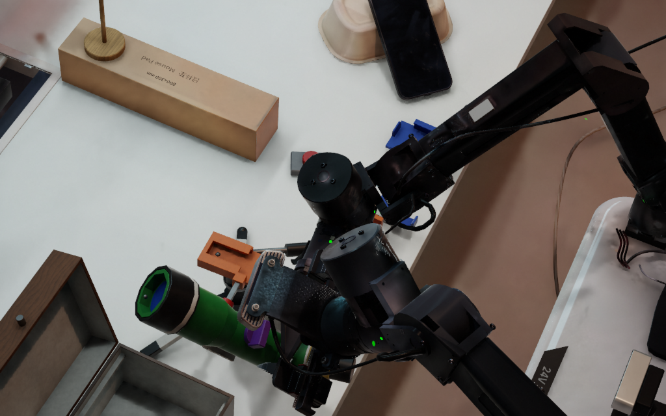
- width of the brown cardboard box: 0.09 metres
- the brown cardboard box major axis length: 0.31 metres
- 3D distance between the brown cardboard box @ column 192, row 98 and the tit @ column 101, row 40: 0.15 metres
